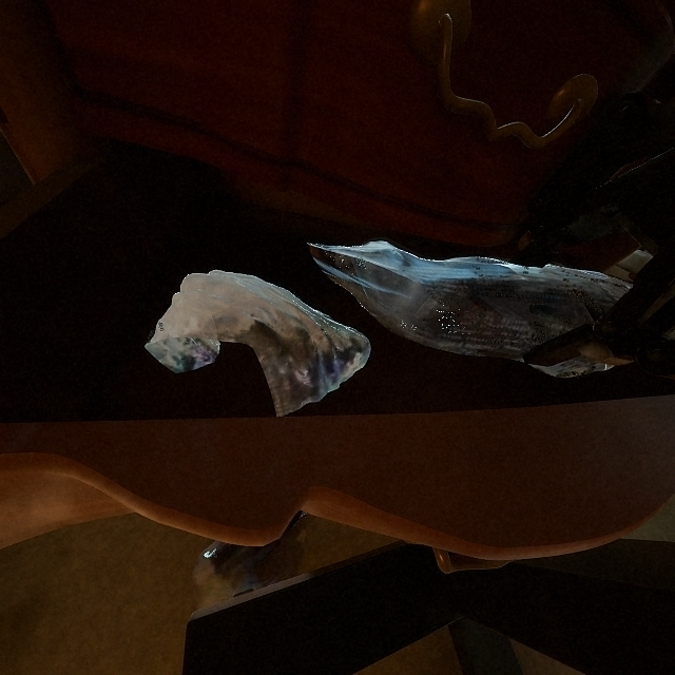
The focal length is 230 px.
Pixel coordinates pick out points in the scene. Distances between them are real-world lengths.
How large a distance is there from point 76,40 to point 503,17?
179mm

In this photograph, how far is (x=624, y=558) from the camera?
15.4cm

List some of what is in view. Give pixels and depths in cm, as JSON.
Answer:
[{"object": "plastic wrap", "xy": [329, 348], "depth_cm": 13.9}, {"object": "crumpled clear plastic packaging", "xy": [467, 287], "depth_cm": 14.0}]

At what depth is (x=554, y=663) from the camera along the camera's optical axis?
34.5cm

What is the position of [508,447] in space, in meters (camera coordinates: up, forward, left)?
(-0.038, 0.079, -0.059)

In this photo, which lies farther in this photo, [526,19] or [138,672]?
[138,672]

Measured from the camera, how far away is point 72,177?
0.368 ft

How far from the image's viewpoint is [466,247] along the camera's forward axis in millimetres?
377

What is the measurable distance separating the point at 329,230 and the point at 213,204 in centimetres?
14.8

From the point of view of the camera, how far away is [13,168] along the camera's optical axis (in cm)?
25.0

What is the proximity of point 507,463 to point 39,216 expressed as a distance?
204 millimetres

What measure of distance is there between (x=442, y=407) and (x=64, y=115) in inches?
11.43

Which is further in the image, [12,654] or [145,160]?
[12,654]

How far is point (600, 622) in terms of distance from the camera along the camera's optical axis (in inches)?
5.50

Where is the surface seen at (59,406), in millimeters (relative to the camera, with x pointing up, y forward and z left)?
(-33, 110, 134)

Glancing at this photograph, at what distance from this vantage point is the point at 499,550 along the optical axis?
0.197 feet

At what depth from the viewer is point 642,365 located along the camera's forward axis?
3.77 inches

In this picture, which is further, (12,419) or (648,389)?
(648,389)
